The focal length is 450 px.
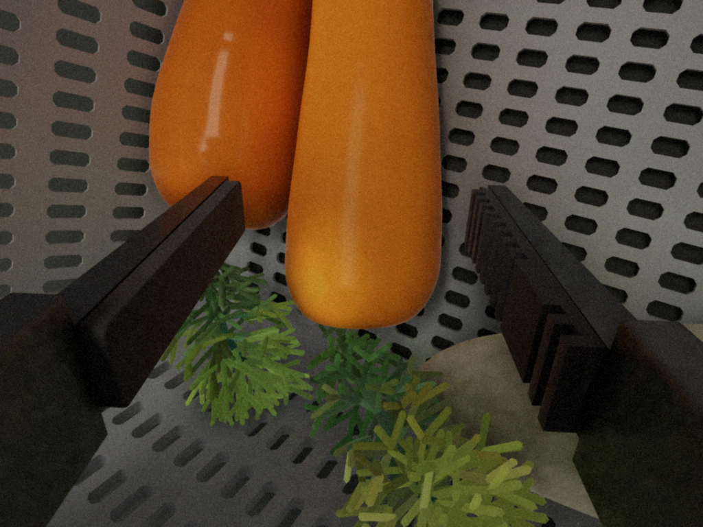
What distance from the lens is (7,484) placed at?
39 millimetres

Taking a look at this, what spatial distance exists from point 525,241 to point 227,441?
90 mm

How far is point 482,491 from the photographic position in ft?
0.228

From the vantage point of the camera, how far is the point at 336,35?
0.101m

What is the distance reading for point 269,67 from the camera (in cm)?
11.1

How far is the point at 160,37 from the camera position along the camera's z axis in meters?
0.170

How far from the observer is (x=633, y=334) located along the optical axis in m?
0.042

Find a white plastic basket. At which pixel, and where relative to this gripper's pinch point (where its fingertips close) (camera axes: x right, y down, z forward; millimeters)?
(498, 97), offset (37, -31, 20)

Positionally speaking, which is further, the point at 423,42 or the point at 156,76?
the point at 156,76

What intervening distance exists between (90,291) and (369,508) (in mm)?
54

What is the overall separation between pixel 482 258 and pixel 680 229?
55mm

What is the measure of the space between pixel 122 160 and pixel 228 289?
0.338 feet

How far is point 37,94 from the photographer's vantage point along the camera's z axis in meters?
0.108

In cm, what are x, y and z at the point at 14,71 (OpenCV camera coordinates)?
(-7.7, -4.4, 10.3)

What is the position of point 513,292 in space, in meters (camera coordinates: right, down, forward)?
(0.023, 0.004, 0.064)

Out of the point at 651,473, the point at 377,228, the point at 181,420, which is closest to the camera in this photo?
the point at 651,473

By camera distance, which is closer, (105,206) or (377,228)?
(377,228)

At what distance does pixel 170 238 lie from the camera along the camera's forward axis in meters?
0.068

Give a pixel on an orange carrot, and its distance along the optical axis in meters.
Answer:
[390,94], 0.099 meters
